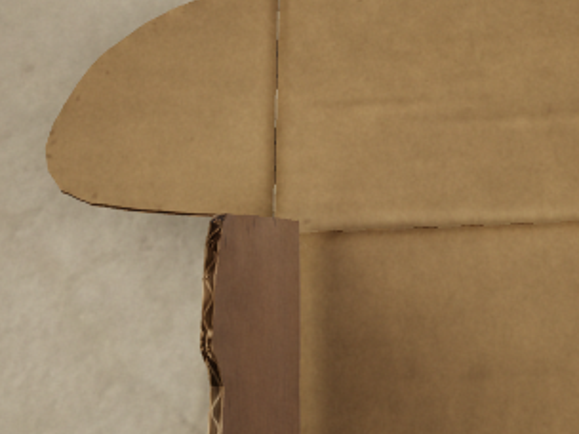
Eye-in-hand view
The z-distance from the camera to the surface at (429, 324) is 12.5 cm.
From the viewpoint of this photo, the surface at (368, 8) is 14.8 cm away.
Given the surface at (343, 372) and the surface at (248, 278), the farther one from the lens is the surface at (343, 372).
As the crow flies, the surface at (277, 404) to the surface at (128, 259) is 8.0 cm.
Looking through the camera, the surface at (128, 259) is about 17.2 cm away.
The difference in camera distance, the surface at (526, 391) minus the surface at (277, 404), is 2.0 cm.
